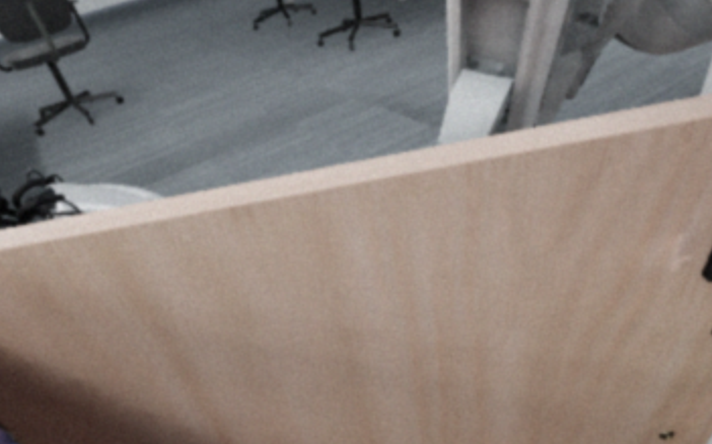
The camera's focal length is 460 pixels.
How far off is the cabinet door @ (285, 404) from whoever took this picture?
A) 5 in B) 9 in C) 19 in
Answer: B
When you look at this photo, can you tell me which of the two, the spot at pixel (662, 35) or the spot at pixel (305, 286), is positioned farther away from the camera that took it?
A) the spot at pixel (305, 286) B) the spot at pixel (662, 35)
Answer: B
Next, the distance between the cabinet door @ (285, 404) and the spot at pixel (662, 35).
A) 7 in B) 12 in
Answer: B
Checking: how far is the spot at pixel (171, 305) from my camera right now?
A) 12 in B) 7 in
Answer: B
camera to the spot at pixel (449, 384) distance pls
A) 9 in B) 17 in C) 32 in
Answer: A
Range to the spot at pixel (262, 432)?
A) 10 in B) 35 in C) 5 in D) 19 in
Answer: A
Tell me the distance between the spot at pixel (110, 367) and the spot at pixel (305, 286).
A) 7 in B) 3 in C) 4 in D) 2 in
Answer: C
